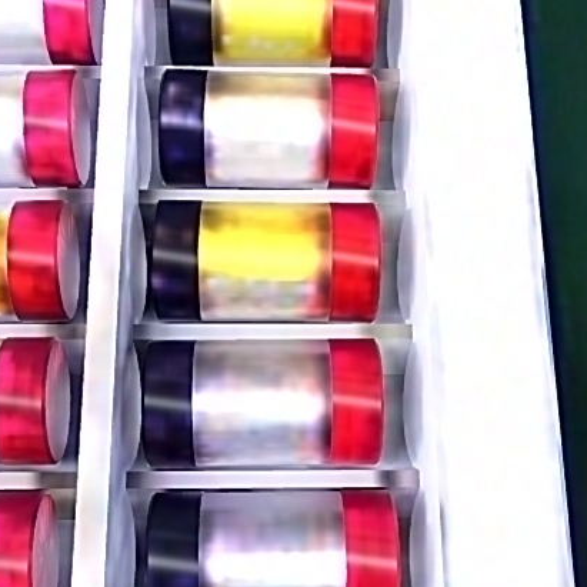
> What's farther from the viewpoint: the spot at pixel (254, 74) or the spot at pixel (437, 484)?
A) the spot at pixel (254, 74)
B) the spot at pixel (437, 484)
A)
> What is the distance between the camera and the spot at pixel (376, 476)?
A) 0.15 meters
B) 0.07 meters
A)
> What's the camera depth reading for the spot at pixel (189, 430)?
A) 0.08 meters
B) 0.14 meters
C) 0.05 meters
B)
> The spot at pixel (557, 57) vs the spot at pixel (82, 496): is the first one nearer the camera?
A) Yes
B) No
B)
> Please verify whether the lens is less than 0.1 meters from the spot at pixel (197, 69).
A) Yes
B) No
B)
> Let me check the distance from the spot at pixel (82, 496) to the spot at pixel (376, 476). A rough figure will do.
0.04 meters
